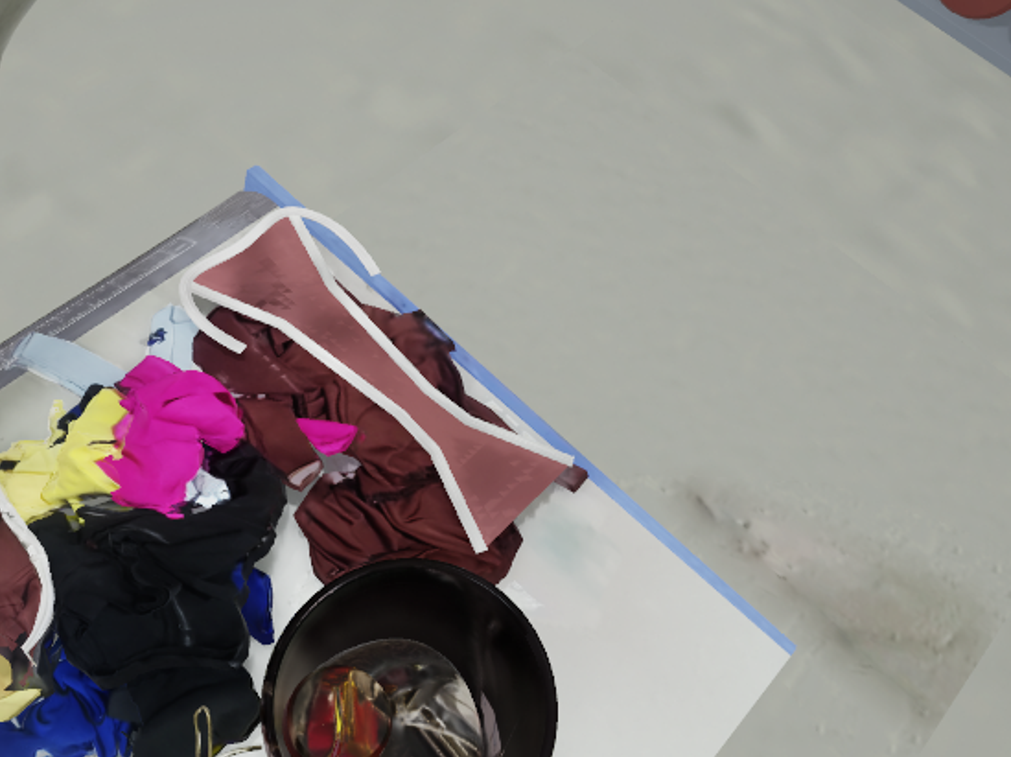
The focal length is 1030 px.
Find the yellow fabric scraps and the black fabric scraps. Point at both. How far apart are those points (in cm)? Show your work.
Yellow fabric scraps: pixel (78, 465), depth ≈ 63.5 cm
Black fabric scraps: pixel (137, 562), depth ≈ 60.8 cm
Difference across the image ≈ 7.1 cm
Depth difference = 63.5 − 60.8 = 2.7 cm
Total distance = √(difference across the image² + depth difference²) = √(7.1² + 2.7²) = 7.6 cm
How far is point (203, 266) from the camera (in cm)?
75.6
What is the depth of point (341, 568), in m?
0.67
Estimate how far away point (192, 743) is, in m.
0.60
